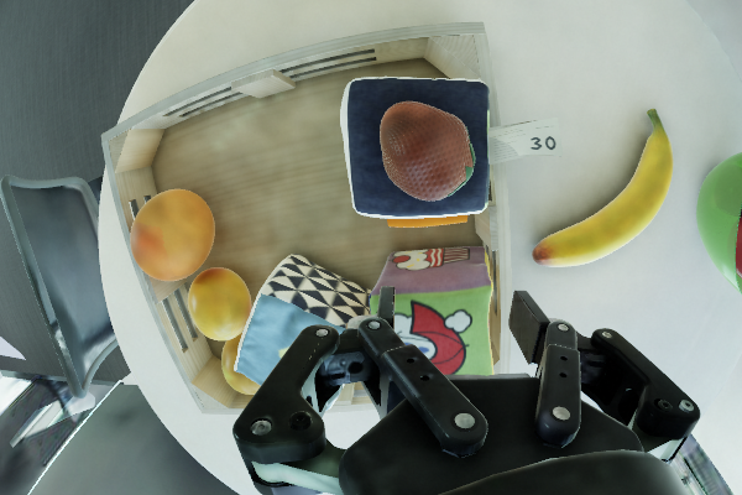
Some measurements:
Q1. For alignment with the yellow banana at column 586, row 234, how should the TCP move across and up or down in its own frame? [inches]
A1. Move the gripper 4.8 inches right and 0.8 inches up.

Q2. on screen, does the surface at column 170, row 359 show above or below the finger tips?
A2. The surface at column 170, row 359 appears below the finger tips in the 2D image.

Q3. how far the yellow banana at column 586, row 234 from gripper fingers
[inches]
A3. About 5.8 inches straight-line.

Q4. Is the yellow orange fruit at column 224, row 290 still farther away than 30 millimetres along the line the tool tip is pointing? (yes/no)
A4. yes

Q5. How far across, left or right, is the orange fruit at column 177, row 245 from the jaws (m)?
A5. 0.188 metres left, roughly.

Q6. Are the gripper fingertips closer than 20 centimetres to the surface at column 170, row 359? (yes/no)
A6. no

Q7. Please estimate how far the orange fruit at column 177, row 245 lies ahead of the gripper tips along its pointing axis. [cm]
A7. The orange fruit at column 177, row 245: 4.2 centimetres.

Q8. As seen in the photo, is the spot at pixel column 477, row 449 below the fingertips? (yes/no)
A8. Yes.

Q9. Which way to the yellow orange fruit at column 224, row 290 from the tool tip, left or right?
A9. Left, that's it.

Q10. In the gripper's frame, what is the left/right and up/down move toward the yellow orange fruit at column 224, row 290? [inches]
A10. To line the gripper up with the yellow orange fruit at column 224, row 290 in its own frame, it should move 6.5 inches left and 0.9 inches down.

